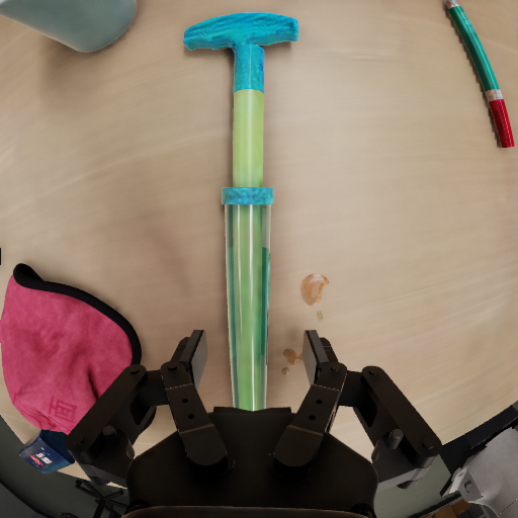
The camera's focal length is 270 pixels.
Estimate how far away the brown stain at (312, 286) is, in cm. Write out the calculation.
Actual size ≈ 2.4 cm
Edge pixels: (305, 303), (319, 274)
Size in pixels = √((319 - 305)² + (303 - 274)²) = 32 px
Distance from the camera = focal length · actual size / size in pixels = 270 · 2.4 / 32 = 20.2 cm
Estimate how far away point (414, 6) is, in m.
0.123
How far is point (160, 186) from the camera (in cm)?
16.5
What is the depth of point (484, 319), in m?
0.200
